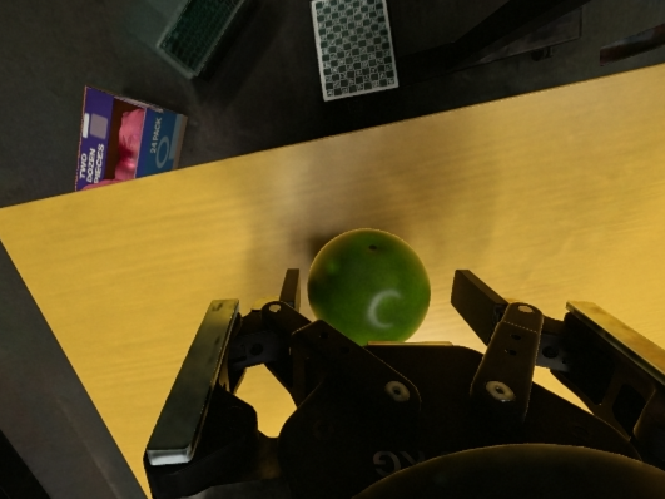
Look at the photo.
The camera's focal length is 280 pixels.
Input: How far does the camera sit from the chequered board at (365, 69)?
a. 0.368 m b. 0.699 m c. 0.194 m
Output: b
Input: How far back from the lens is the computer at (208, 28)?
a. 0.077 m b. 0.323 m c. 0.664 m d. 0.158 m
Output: c
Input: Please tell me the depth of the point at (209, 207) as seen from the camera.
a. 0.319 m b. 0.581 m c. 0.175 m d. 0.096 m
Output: c
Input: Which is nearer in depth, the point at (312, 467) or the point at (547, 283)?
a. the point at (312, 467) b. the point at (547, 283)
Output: a
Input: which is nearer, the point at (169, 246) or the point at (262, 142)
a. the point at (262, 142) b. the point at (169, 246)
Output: b
